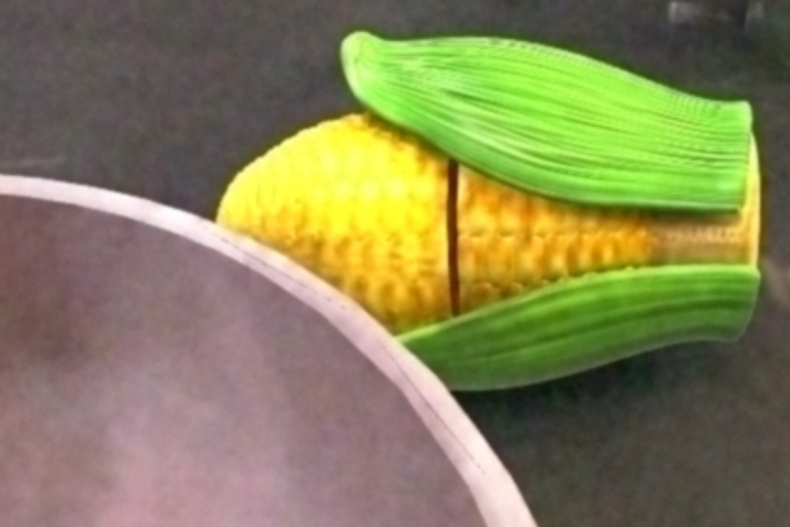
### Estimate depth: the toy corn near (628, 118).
136 millimetres or so.

